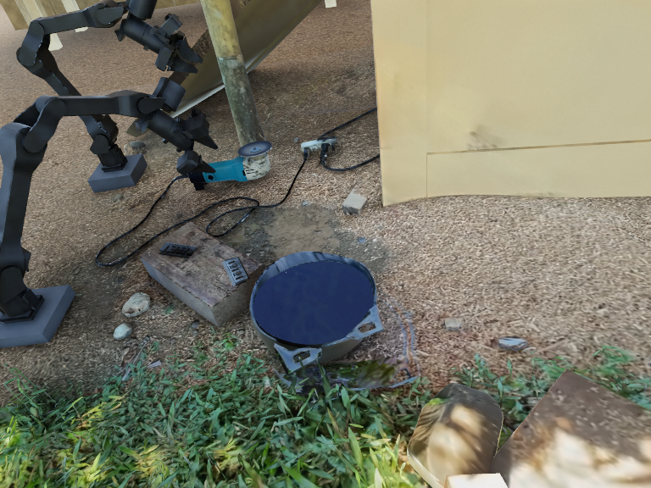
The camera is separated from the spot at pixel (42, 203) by 136.8 centimeters.
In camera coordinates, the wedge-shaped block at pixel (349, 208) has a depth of 104.3 centimeters.
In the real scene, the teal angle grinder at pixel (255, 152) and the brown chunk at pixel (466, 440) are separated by 91.4 centimeters, point to point.
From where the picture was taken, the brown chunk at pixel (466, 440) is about 52.2 centimeters away.
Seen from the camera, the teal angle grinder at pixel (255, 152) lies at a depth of 119.1 centimeters.
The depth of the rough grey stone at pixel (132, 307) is 90.5 centimeters.
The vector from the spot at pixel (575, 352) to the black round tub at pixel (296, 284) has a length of 49.3 centimeters.
